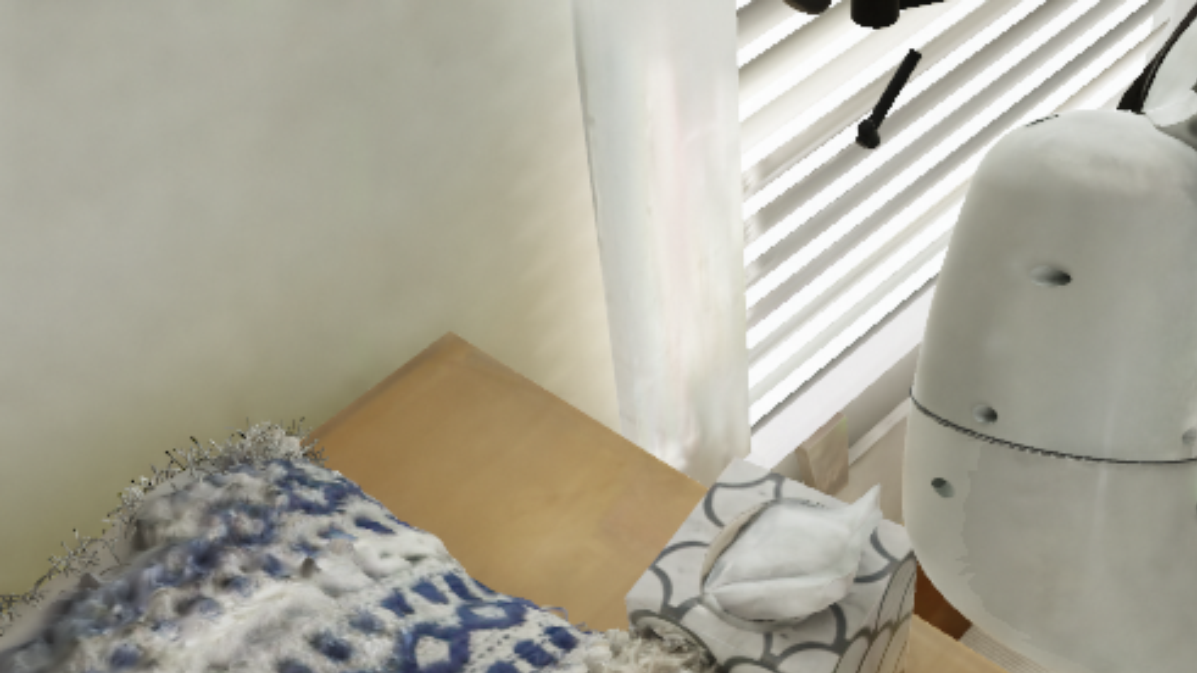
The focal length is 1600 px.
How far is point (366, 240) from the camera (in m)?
1.071
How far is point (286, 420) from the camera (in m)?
1.099
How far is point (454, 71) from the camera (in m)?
1.055
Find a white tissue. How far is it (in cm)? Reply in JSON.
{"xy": [800, 547], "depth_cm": 78.8}
